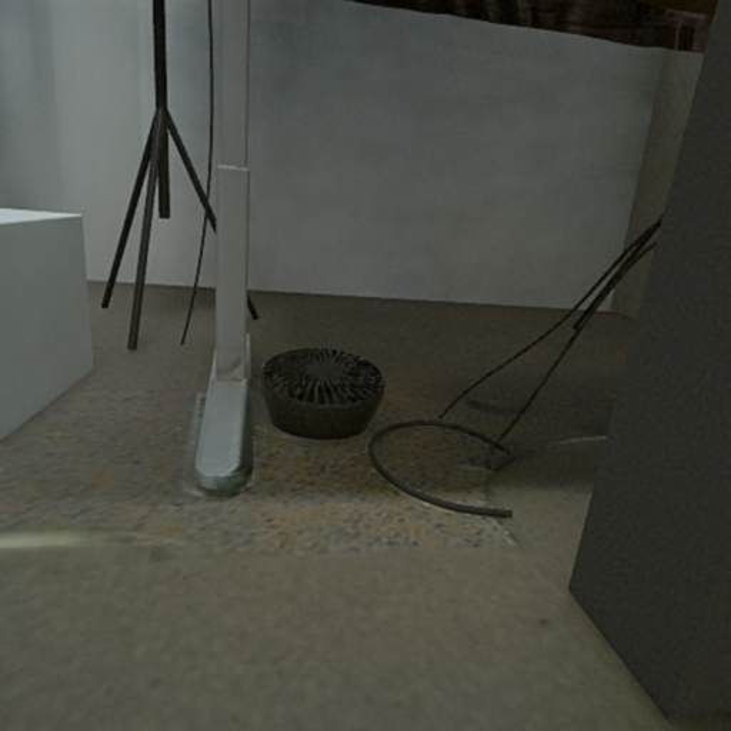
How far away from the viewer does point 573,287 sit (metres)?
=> 2.12
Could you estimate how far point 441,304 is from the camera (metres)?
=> 1.97
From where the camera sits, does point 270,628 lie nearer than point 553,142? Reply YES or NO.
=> YES
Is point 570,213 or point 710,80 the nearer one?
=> point 710,80
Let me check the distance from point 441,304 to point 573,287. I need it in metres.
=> 0.58
